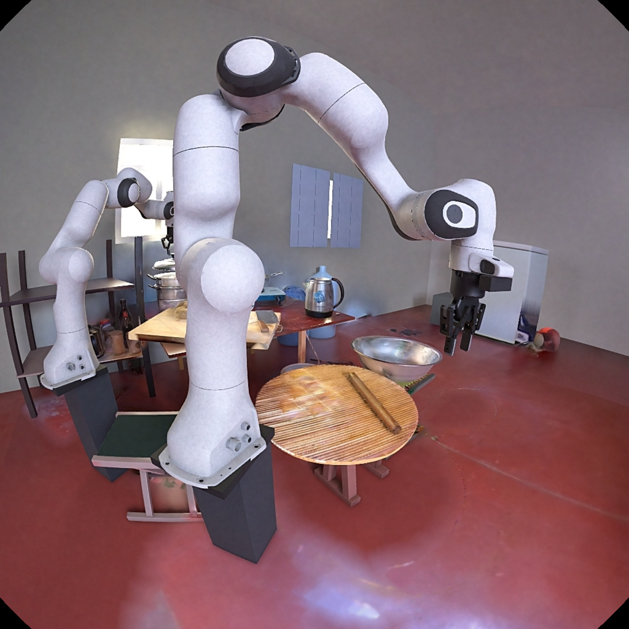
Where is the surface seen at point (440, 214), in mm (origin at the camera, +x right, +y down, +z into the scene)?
(206, -163, 426)

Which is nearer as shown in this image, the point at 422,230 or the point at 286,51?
the point at 286,51

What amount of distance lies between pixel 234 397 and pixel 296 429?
288 millimetres

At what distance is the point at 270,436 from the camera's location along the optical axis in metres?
0.562

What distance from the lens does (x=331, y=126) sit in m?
0.394

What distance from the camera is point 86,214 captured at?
0.653 meters

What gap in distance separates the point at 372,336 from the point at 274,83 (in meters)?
1.093

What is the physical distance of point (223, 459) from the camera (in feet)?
1.472

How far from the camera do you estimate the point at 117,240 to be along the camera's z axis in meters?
1.441

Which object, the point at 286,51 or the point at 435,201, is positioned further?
the point at 435,201

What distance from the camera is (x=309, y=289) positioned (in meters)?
1.463

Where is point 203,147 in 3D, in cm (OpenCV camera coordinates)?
(-16.2, -24.3, 35.4)

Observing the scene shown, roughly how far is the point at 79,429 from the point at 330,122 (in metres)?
1.155

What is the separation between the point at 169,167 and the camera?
1528 mm

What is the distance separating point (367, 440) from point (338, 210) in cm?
221.8

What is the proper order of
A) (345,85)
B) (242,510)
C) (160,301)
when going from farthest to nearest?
(160,301) → (242,510) → (345,85)

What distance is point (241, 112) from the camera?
1.219 feet
